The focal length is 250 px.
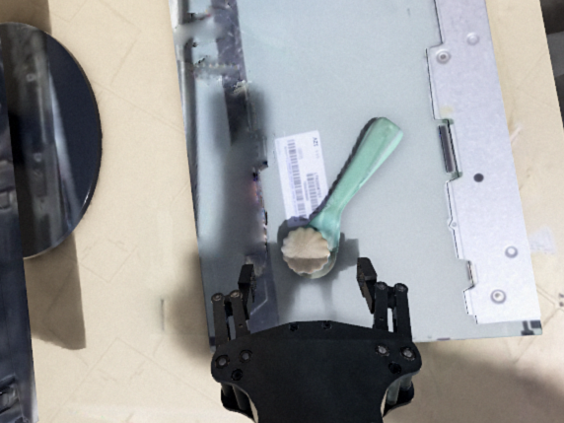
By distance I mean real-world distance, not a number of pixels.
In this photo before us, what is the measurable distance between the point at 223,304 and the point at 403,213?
0.505ft

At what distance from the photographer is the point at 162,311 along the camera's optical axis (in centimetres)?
24.8

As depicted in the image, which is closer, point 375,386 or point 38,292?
point 375,386

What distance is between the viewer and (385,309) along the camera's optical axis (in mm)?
134

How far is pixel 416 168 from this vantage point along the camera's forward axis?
20.4cm

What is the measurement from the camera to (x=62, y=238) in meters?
0.250

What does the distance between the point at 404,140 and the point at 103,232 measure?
0.292m

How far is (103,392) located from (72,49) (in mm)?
343

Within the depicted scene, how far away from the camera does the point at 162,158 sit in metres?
0.251

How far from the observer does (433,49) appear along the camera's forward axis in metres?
0.200

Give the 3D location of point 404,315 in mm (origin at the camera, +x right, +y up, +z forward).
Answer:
(62, -52, 129)

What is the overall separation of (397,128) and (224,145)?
14.8 centimetres

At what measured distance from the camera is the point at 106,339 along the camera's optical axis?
0.251 metres

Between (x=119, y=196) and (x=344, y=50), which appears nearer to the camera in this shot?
(x=344, y=50)

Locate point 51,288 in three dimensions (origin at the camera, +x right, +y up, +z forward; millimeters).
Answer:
(-227, -75, 256)

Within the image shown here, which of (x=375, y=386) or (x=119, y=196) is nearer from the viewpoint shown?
(x=375, y=386)

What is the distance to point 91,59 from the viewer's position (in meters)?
0.259
